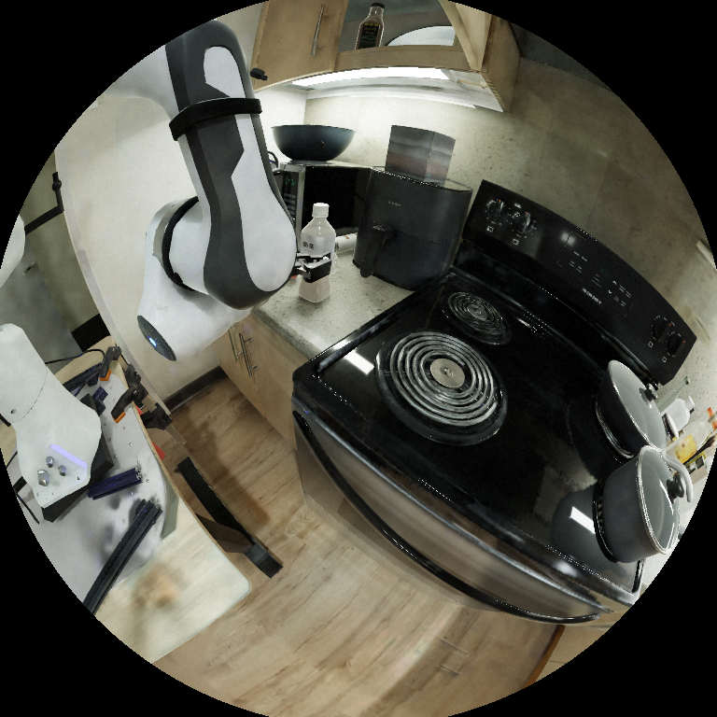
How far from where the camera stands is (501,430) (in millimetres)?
330

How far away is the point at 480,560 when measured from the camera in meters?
0.270

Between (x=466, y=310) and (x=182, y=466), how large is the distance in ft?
4.116

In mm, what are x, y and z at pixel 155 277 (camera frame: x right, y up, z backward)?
(-197, 78, -183)

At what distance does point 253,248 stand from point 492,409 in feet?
1.189

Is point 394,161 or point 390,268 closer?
point 394,161

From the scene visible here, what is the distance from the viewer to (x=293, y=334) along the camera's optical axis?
0.482m

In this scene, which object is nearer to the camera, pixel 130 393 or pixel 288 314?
pixel 130 393

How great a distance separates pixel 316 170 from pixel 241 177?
0.548 m

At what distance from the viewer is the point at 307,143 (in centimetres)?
56.3

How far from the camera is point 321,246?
460mm

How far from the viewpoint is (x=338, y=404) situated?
12.39 inches

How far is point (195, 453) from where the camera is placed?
104.6 centimetres

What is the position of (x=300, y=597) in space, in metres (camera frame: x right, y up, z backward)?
(-0.239, -0.975, -0.696)

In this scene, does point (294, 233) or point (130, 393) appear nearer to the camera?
point (294, 233)

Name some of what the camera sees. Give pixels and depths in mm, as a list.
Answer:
- oven door handle (513, 591): 264 mm
- pot (615, 486): 212 mm
- black air fryer (410, 245): 564 mm

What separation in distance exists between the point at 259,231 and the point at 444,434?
30.7cm

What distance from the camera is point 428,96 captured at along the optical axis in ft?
1.559
